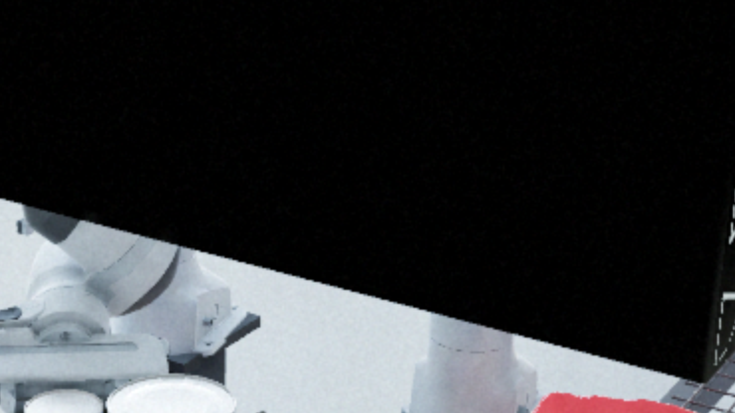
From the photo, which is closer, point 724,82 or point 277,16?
point 724,82

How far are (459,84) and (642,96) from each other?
117mm

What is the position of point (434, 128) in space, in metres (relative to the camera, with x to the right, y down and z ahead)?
(0.041, -0.049, 1.046)

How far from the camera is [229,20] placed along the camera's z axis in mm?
1100

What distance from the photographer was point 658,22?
3.128 feet

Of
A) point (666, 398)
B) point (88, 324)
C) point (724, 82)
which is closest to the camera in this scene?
point (724, 82)

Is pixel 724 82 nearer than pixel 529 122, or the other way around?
pixel 724 82

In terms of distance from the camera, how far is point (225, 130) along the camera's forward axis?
1.128 meters

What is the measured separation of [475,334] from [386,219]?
3.453 ft

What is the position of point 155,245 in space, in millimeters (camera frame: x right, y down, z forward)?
(-217, 40, 1701)

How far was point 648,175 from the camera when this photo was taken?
38.72 inches

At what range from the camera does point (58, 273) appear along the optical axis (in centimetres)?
171.8

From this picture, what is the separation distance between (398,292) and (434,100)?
136 mm

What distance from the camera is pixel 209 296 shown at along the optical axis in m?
2.434

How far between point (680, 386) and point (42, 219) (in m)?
1.115

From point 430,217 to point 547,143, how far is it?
9.9cm

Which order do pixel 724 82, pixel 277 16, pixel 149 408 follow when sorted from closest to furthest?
1. pixel 724 82
2. pixel 277 16
3. pixel 149 408

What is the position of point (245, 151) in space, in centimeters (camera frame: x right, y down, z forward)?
(-8.2, -3.7, 112.5)

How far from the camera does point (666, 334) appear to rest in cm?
100.8

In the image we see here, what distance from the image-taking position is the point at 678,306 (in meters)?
0.999

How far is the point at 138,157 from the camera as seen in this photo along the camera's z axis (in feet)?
3.852

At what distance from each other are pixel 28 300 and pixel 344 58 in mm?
771
